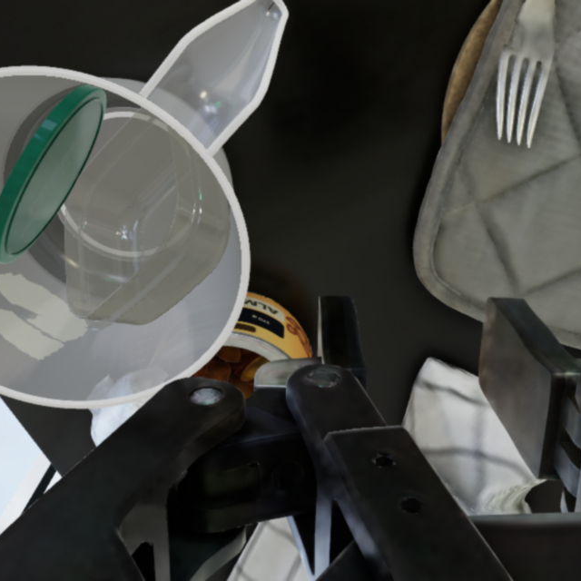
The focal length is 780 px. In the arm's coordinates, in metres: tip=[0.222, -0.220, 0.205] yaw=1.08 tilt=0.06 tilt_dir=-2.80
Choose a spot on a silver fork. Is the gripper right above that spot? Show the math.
Silver fork: pixel (535, 43)
Going straight down, the gripper lands at: (355, 162)
Offset right in the picture ≈ 0.077 m
Offset up in the picture ≈ 0.057 m
Picture right, in the arm's axes = (cos(yaw), sin(yaw)) = (cos(1.08), sin(1.08)) = (0.471, 0.882)
Picture up, in the arm's axes = (-sin(yaw), cos(yaw)) = (-0.882, 0.471)
Move = offset right * picture right + offset up * picture up = 0.077 * (0.471, 0.882) + 0.057 * (-0.882, 0.471) = (-0.014, 0.095) m
Target = tip + move = (0.222, -0.220) + (-0.014, 0.095) = (0.208, -0.125) m
Length of the move = sqrt((-0.014)^2 + 0.095^2) = 0.096 m
Lined up (within 0.02 m)? 0.096 >= 0.02, so no
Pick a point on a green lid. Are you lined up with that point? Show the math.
Green lid: pixel (53, 151)
Going straight down, the gripper lands at: (355, 162)
Offset right in the picture ≈ -0.127 m
Offset up in the picture ≈ 0.016 m
Picture right, in the arm's axes = (cos(yaw), sin(yaw)) = (cos(1.08), sin(1.08)) = (0.471, 0.882)
Picture up, in the arm's axes = (-sin(yaw), cos(yaw)) = (-0.882, 0.471)
Move = offset right * picture right + offset up * picture up = -0.127 * (0.471, 0.882) + 0.016 * (-0.882, 0.471) = (-0.074, -0.104) m
Target = tip + move = (0.222, -0.220) + (-0.074, -0.104) = (0.148, -0.324) m
Length of the move = sqrt((-0.074)^2 + (-0.104)^2) = 0.128 m
Lined up (within 0.02 m)? 0.128 >= 0.02, so no
